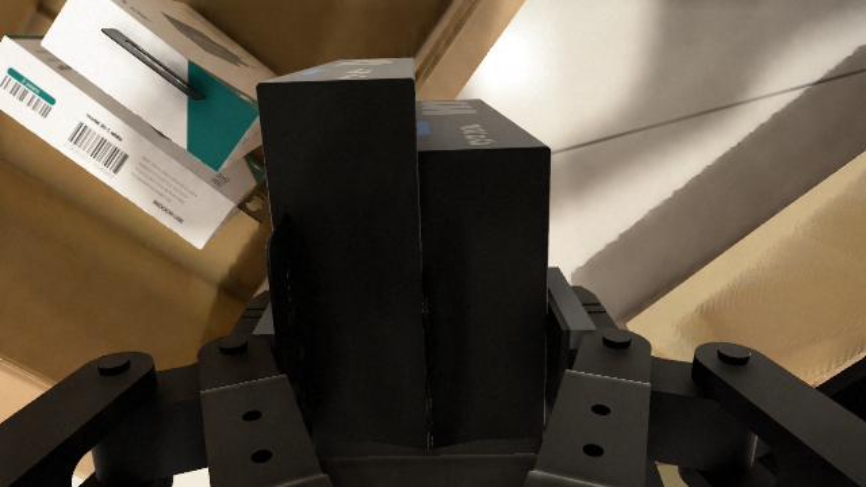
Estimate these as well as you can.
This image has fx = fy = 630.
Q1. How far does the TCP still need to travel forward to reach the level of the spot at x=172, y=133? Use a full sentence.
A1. For the fingertips to be even with the spot at x=172, y=133, the arm must advance 171 millimetres.

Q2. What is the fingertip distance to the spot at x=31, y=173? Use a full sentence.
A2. Right now, the spot at x=31, y=173 is 428 millimetres from the gripper tips.

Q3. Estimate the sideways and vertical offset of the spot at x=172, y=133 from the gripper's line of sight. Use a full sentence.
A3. In the wrist camera view, aligning the jaws with the spot at x=172, y=133 takes a move of 122 millimetres left and 17 millimetres up.

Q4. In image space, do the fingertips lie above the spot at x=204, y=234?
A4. No.

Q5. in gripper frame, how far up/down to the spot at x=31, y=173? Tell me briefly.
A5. Move 34 millimetres down.

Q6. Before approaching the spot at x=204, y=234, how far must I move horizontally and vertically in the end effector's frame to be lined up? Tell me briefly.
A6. It's 130 millimetres left and 51 millimetres down.

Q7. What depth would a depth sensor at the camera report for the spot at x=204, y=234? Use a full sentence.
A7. The distance from the camera to the spot at x=204, y=234 is 377 millimetres.

